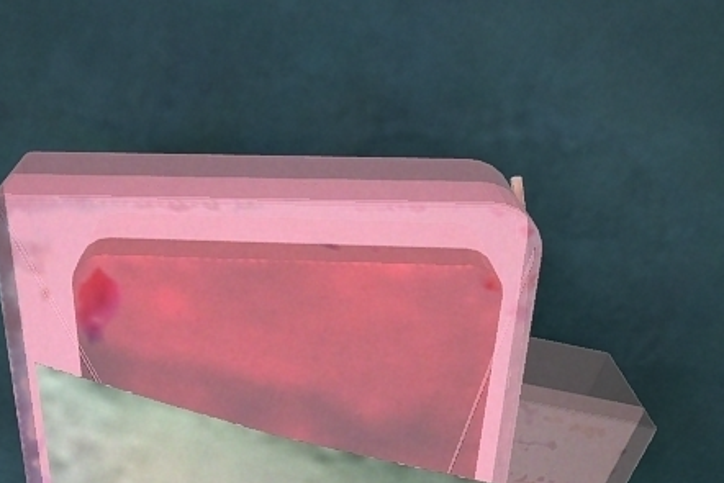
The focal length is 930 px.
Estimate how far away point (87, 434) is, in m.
0.147
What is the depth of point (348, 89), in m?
0.193
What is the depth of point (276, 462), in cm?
14.9
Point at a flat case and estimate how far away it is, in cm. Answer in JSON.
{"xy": [289, 388], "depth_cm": 14.3}
